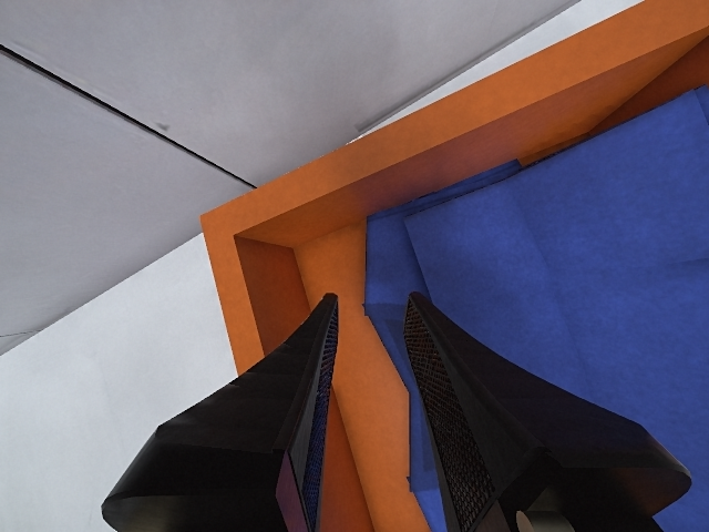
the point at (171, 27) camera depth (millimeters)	97
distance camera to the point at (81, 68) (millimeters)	97
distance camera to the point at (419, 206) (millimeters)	177
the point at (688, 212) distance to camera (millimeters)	108
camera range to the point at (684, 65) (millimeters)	104
